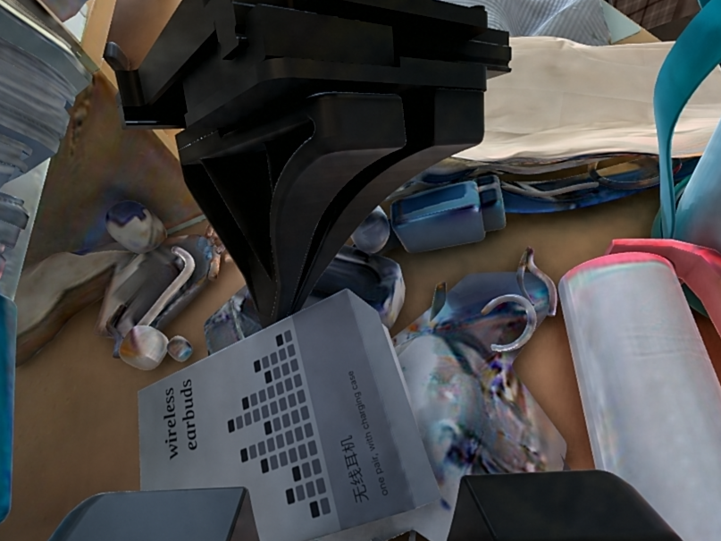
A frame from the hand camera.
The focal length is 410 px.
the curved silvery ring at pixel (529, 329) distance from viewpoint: 17 cm
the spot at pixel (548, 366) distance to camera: 18 cm
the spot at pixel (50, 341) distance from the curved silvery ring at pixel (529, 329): 31 cm
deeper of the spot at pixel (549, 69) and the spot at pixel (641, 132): The spot at pixel (549, 69)
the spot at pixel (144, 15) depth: 44 cm
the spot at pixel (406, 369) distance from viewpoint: 19 cm
